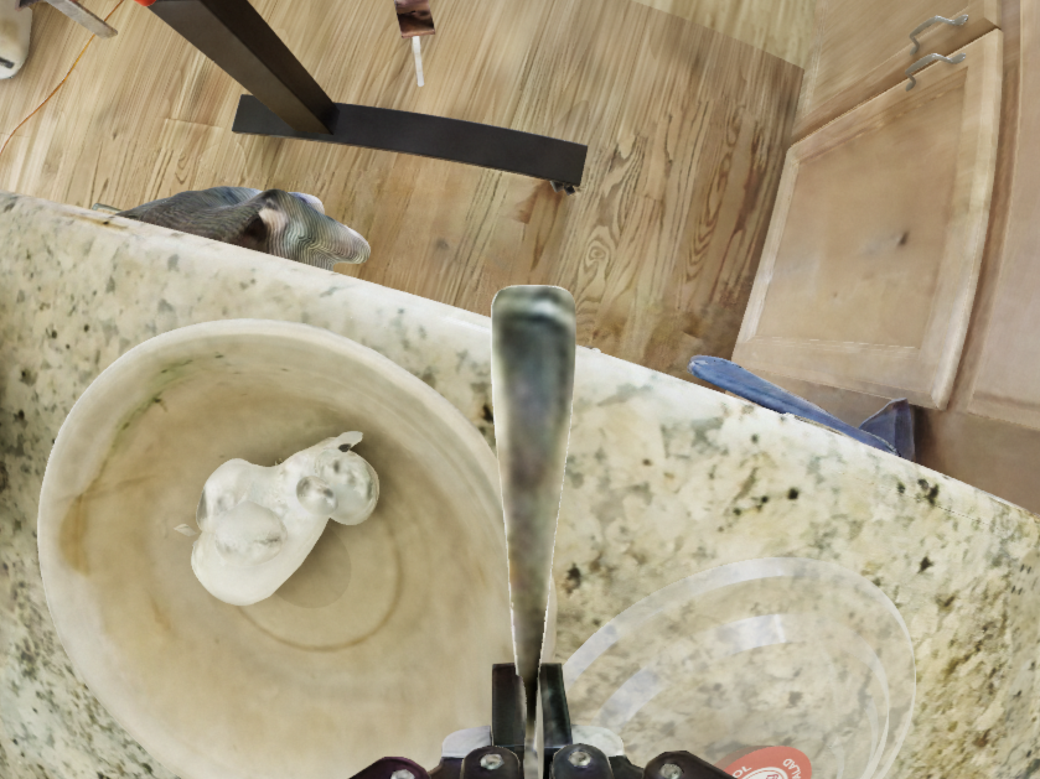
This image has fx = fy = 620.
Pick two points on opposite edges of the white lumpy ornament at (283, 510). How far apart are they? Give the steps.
Physical size ≈ 4.3 cm
Endpoints: (242, 459), (312, 547)
Size in the image = √((312 − 242)² + (547 − 459)²) = 112 px
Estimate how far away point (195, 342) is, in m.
0.185
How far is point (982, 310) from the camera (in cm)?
43.5
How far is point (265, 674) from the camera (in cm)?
25.8
